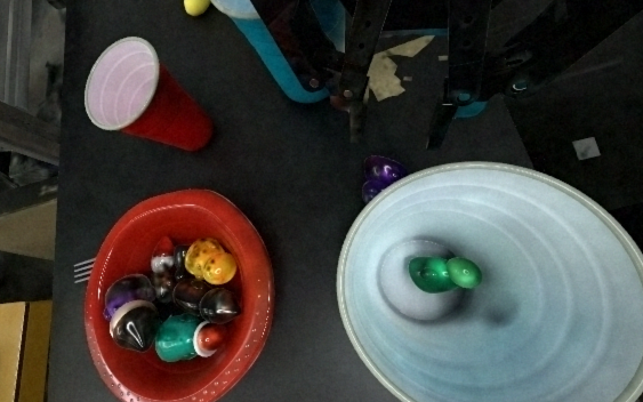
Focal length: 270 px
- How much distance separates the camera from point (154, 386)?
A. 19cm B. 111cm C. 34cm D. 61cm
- A
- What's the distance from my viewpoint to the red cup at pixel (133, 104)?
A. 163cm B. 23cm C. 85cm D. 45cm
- B
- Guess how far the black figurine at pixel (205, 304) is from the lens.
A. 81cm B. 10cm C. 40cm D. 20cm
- D
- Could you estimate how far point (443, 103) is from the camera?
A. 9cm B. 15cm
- B
